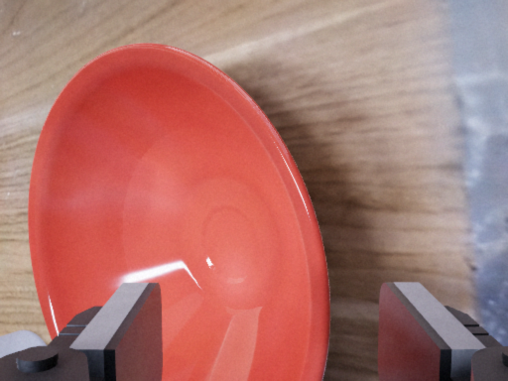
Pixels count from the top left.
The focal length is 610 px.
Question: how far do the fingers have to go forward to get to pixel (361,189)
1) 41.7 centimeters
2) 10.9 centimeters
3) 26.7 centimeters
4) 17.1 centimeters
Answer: 2

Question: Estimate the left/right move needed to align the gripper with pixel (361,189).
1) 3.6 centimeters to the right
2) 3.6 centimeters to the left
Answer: 1

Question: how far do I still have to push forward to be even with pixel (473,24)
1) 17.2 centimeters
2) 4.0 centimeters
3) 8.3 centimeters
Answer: 3

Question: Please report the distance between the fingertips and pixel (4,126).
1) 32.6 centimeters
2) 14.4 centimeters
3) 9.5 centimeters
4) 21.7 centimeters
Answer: 1

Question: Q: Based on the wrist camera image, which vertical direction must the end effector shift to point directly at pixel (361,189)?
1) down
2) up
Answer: 2

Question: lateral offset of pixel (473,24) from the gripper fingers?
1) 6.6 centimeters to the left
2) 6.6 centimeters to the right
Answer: 2

